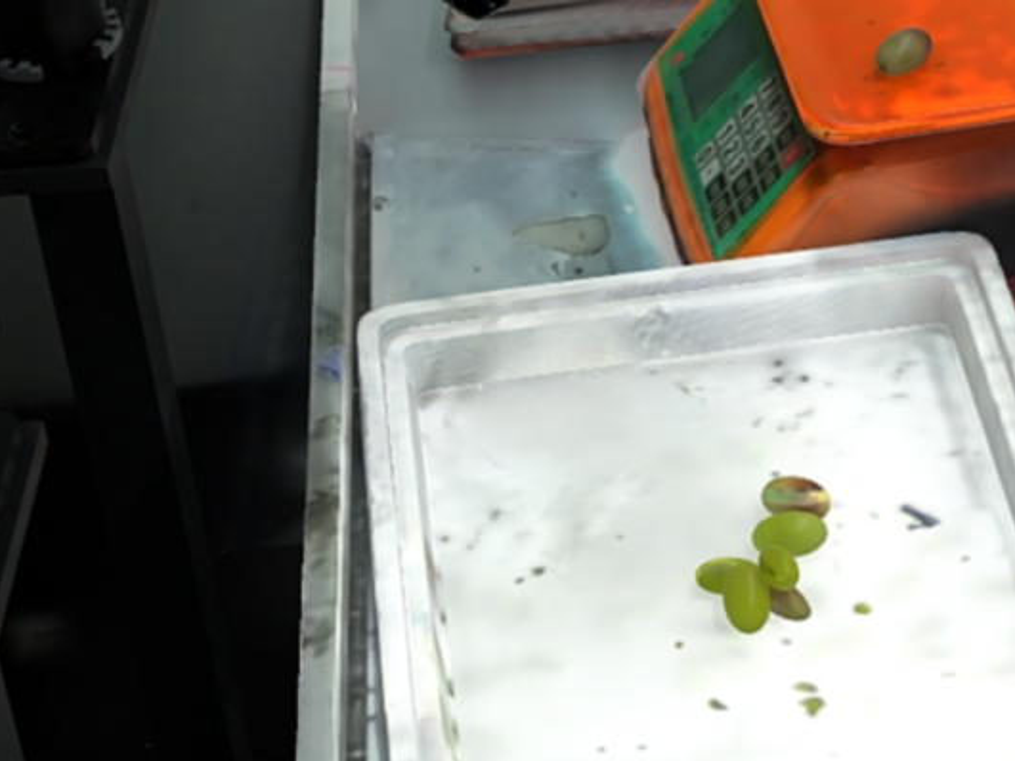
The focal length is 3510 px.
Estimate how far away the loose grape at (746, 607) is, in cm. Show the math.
True span ≈ 3.1 cm
Edge pixels: (746, 562), (746, 634)
Span in the image = 634 - 562 = 72 px
Distance = focal length · true span / span in the image = 3510 · 3.1 / 72 = 151.1 cm
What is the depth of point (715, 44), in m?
1.779
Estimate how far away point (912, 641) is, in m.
1.462
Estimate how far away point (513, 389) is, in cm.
163.7
